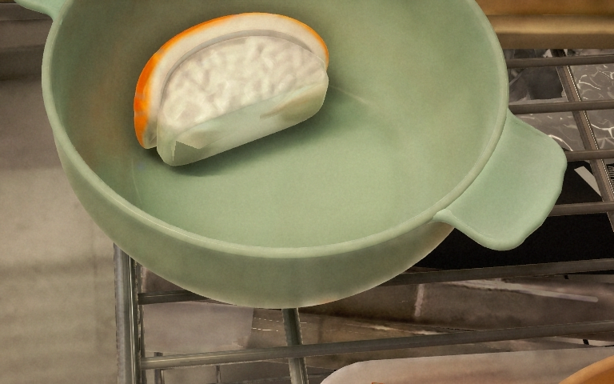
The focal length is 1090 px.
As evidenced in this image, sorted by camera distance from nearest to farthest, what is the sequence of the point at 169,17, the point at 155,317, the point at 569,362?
1. the point at 169,17
2. the point at 569,362
3. the point at 155,317

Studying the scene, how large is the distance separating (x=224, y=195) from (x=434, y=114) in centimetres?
6.6

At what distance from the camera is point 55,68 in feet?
0.911

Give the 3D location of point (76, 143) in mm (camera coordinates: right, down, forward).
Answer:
(-62, -13, 293)

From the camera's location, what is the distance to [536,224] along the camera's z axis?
10.15 inches

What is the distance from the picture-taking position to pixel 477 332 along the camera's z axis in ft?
0.986

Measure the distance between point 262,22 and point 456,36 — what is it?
56 millimetres

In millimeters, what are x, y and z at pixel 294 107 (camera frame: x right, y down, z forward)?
(-4, -25, 319)

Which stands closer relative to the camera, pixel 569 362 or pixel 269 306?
pixel 269 306

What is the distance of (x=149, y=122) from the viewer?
30.3 cm

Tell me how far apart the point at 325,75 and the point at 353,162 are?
0.091ft

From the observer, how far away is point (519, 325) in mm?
938

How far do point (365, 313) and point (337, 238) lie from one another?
2.093ft

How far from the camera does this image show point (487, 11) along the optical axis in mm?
360

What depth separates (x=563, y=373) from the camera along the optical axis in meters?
0.751

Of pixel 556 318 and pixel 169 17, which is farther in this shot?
pixel 556 318

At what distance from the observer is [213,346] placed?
0.921m
